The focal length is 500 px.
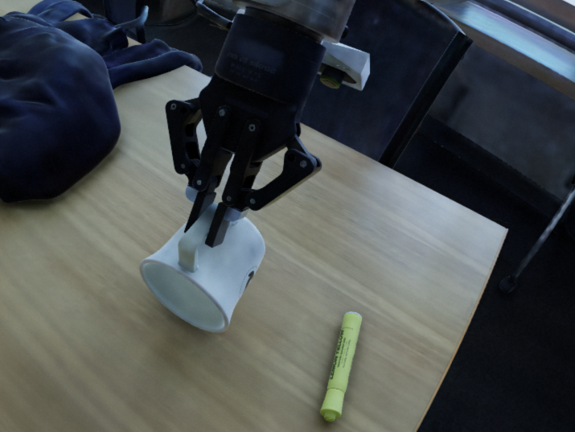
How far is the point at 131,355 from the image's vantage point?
0.436 metres

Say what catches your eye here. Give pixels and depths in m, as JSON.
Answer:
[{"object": "dark blue jacket", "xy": [29, 92], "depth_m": 0.585}, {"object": "yellow marker", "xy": [351, 332], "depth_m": 0.476}, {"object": "white cup", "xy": [199, 295], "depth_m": 0.475}]

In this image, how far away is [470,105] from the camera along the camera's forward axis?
78.32 inches

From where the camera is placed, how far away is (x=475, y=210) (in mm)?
1878

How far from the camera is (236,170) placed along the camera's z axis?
1.194 feet

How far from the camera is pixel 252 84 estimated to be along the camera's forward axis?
1.085 feet

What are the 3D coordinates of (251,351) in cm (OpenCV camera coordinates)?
(-3.5, 13.1, 46.4)

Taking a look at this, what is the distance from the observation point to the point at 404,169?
2.003 m

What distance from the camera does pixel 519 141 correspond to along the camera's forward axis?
188.7 cm

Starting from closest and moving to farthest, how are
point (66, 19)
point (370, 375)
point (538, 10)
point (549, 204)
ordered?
point (370, 375)
point (66, 19)
point (538, 10)
point (549, 204)

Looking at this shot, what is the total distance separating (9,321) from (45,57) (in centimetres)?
40.3

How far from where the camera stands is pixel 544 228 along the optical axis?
6.109ft

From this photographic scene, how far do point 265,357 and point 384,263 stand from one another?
19.3 centimetres

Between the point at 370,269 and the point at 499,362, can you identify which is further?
the point at 499,362

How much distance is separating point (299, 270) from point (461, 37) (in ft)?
1.266

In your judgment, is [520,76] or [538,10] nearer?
[538,10]

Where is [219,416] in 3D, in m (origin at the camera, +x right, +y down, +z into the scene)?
(-0.059, 0.177, 0.410)

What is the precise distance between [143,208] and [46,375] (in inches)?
9.42
